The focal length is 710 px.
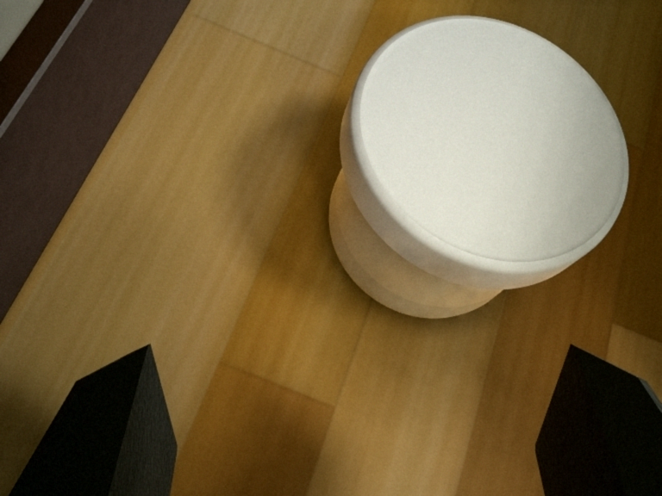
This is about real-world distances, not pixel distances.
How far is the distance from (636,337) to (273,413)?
95 millimetres

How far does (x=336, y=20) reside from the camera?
0.20m

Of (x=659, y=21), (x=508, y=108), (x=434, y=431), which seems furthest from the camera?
(x=659, y=21)

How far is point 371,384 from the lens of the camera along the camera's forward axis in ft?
0.54

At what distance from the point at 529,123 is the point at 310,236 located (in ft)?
0.20

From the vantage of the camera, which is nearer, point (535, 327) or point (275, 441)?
point (275, 441)

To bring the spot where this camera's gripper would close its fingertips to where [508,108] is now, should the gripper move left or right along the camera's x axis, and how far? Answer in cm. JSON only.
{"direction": "right", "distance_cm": 3.1}

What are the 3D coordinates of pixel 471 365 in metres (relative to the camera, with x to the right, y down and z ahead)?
(0.033, 0.028, 0.170)

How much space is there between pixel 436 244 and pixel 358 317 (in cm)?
4.7

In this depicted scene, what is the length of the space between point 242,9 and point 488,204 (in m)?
0.10

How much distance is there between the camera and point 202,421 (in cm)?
15.3

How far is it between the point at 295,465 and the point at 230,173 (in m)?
0.07

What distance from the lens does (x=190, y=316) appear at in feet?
0.53

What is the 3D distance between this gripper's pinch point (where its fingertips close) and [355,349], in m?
0.06

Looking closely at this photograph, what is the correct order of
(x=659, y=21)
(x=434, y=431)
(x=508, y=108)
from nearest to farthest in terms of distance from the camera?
(x=508, y=108) → (x=434, y=431) → (x=659, y=21)

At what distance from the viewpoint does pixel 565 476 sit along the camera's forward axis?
3.76 inches

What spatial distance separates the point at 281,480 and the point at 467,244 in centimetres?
6.6

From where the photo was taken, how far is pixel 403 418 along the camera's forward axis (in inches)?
6.38

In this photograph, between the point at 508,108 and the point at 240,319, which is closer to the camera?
the point at 508,108

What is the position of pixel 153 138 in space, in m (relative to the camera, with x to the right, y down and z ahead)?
(-0.044, -0.027, 0.177)

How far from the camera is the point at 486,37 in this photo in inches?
5.81

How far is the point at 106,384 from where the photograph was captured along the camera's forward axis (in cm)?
8.8

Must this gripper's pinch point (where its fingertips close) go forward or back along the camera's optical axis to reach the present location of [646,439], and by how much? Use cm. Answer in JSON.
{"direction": "back", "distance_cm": 2.0}

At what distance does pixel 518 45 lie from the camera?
0.15m

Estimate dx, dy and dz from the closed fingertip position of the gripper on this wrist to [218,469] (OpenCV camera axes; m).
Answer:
(-0.028, 0.025, 0.048)

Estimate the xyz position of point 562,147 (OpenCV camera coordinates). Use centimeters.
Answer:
(4.6, -2.0, 14.1)
